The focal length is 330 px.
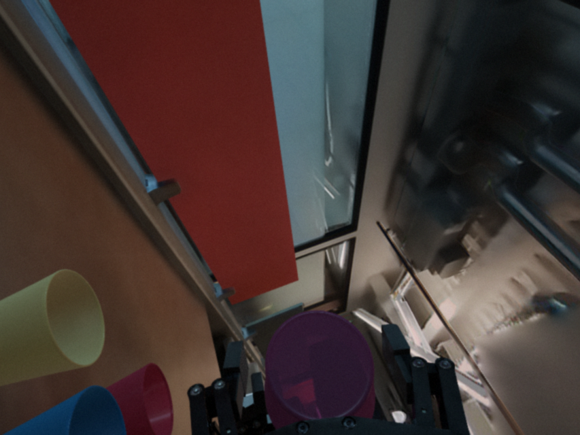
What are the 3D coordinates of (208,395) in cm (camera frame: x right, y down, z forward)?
(-3.5, 7.7, 14.0)

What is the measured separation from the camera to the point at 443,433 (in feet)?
0.354

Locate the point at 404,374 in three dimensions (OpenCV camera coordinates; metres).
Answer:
(0.048, 0.067, 0.139)

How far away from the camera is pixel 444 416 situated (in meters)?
0.133

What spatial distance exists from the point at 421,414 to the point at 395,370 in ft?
0.105

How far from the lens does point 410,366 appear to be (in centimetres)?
14.0

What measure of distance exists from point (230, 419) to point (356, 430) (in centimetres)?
4.7

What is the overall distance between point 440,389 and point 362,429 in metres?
0.039

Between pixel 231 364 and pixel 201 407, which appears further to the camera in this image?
pixel 231 364

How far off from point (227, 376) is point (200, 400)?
0.67 inches

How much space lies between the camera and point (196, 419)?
12.6cm

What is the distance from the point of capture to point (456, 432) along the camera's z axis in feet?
0.354

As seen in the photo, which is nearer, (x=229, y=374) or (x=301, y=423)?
(x=301, y=423)

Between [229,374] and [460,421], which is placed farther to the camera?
[229,374]

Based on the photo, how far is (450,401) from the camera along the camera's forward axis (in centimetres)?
12.2

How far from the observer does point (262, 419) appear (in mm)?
221

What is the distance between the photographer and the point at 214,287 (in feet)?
4.124
